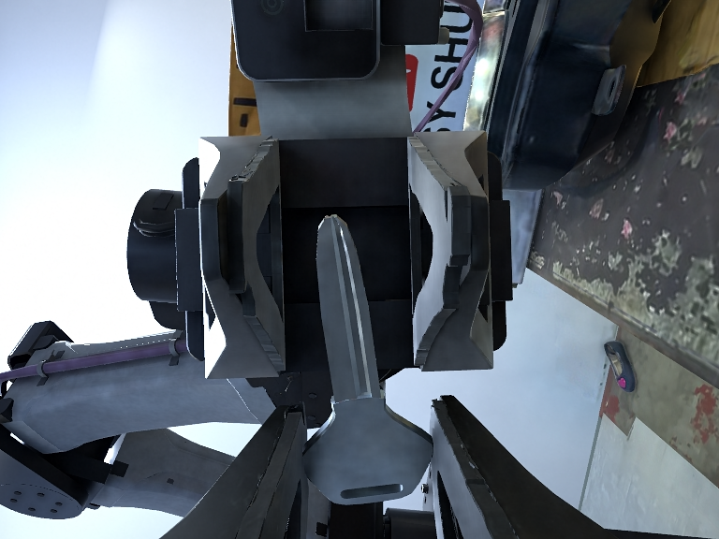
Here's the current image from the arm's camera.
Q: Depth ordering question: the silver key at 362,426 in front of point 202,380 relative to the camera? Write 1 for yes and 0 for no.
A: 1
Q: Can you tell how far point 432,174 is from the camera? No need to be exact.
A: approx. 0.08 m
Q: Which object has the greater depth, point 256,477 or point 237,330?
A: point 237,330
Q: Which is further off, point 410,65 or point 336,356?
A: point 410,65
